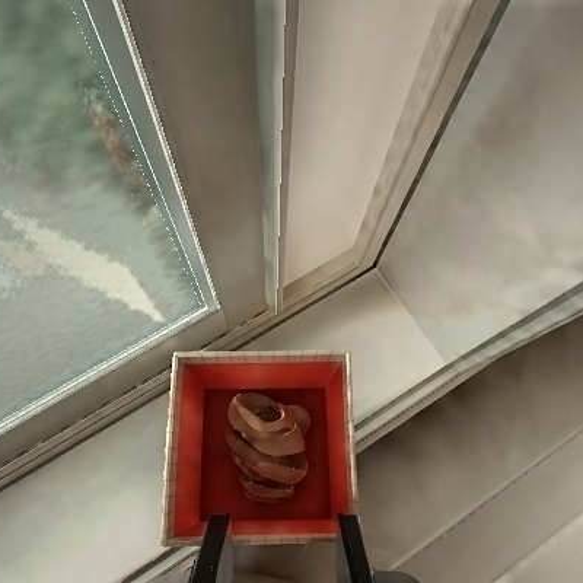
Input: Is the separation between the tan hair clip @ (271,424) and the tool tip below 50 mm?
A) No
B) Yes
Output: A
Input: In the image from the wrist camera, what shift lines the gripper up on the surface at (532,201)?
A) 81 mm to the right and 111 mm up
B) 81 mm to the right and 111 mm down
C) 81 mm to the left and 111 mm down
D) 81 mm to the left and 111 mm up
Output: A
Input: how far ahead of the gripper tips is the surface at (532,201) along its axis
Output: 8 mm.
Input: Please say distance from gripper finger tip until the surface at (458,507).
A) 267 mm
B) 436 mm
C) 100 mm
D) 163 mm
Output: A
